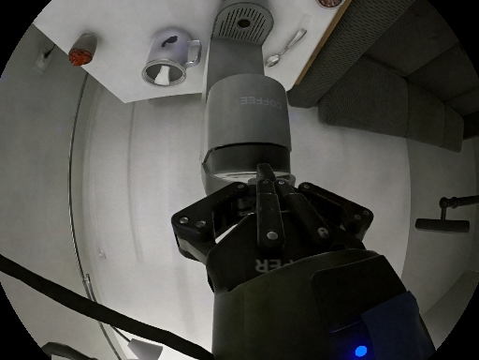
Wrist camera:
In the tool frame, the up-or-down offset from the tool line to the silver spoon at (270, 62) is 16 cm up.
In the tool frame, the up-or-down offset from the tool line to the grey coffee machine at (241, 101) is 6 cm up.
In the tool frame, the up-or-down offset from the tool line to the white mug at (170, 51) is 16 cm up.
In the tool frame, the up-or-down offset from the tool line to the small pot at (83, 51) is 21 cm up.
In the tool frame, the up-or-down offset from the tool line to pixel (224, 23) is 21 cm up.
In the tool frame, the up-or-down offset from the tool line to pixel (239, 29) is 20 cm up.
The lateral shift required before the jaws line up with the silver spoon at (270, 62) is 7 cm to the right.
